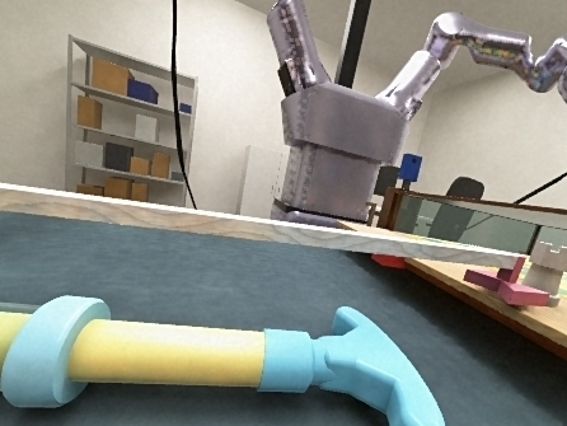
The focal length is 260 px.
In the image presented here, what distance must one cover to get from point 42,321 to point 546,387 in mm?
231

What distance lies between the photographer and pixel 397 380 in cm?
8.0

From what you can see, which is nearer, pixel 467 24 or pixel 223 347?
pixel 223 347

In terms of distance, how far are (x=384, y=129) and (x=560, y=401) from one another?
553mm

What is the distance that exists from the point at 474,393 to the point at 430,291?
0.158m

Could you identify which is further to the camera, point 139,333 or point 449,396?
point 449,396

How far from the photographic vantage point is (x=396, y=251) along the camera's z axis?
0.389 feet

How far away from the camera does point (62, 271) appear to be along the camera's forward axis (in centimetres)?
16.8

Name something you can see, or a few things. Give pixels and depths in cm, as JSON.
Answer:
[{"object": "blue block", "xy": [406, 173], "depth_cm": 40.6}, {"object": "water gun", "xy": [76, 338], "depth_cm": 7.9}, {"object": "long thin stick", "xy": [202, 223], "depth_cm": 10.4}, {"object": "white rook", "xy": [556, 262], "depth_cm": 13.8}]

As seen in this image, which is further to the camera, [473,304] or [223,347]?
[473,304]

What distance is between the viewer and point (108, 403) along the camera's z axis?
83 mm

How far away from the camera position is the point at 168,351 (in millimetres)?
81

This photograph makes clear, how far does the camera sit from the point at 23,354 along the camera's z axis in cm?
7.0

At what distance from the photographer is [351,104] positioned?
1.846ft

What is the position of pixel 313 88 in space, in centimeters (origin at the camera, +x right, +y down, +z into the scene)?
(6.7, -24.4, 54.5)

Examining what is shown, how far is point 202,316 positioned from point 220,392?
0.180 ft

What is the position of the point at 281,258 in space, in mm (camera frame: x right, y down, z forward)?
(1, 53, 278)

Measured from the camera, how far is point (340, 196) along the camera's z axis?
592mm
